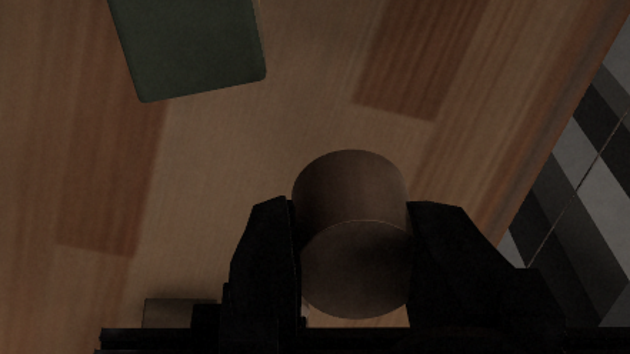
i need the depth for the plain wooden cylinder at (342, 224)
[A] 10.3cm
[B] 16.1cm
[B] 16.1cm

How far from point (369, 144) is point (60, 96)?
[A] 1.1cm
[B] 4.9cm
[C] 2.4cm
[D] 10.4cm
[D] 10.4cm

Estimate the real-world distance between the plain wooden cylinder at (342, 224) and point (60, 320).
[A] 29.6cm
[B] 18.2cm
[B] 18.2cm

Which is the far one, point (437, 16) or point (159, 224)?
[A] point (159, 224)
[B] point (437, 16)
[A] point (159, 224)

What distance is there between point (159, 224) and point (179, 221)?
0.7cm

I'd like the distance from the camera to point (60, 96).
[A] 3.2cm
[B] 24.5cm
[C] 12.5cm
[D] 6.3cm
[B] 24.5cm

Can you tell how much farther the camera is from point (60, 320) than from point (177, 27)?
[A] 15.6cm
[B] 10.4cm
[A] 15.6cm

